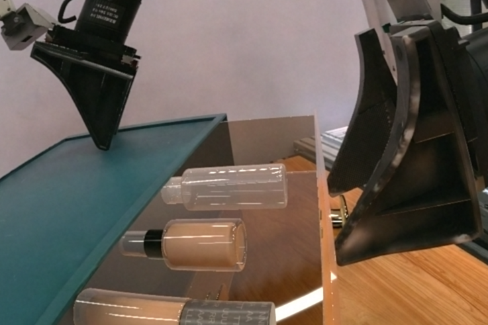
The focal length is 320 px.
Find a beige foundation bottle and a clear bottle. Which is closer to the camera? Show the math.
Beige foundation bottle: pixel (210, 247), depth ≈ 20.1 cm
Clear bottle: pixel (245, 190), depth ≈ 27.1 cm
Depths: 20.1 < 27.1
Closer to the camera: beige foundation bottle
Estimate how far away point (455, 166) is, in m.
0.127
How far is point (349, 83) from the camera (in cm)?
73.8
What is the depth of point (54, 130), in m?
0.500
